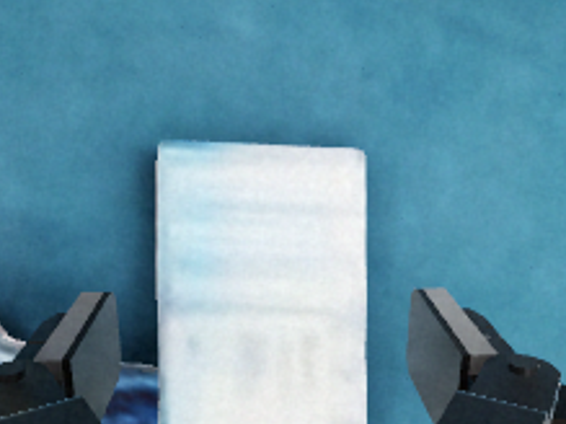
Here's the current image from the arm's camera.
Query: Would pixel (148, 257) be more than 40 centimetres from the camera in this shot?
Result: no
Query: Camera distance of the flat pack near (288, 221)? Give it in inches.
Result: 6.6
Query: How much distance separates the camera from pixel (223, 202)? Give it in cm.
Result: 16.8
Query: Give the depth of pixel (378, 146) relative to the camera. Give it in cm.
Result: 18.9
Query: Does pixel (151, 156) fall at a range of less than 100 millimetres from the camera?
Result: no
